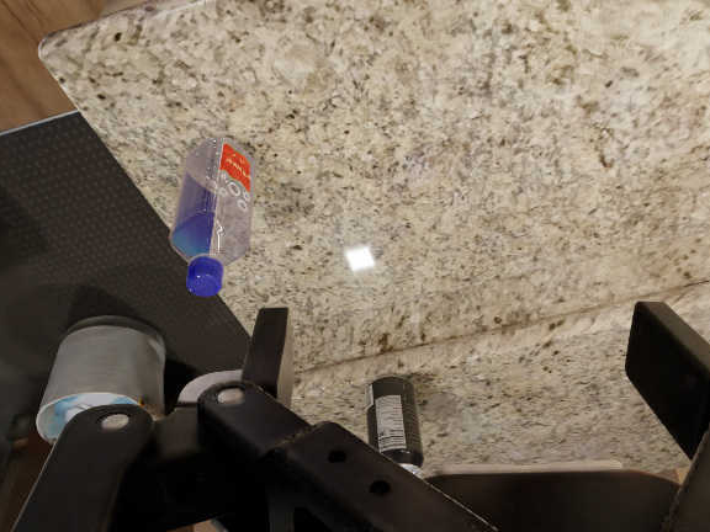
Relative to the camera, pixel <660, 296> is deeper than pixel <344, 509> by 68.3 centimetres.
The difference in camera distance, pixel <679, 463> minus pixel <248, 324>, is 17.1 centimetres.
Between pixel <340, 136> and pixel <255, 516>, the nearer to the camera turns out to be pixel <255, 516>.
Relative to the camera, pixel <471, 381> sits at a depth of 83.4 centimetres.
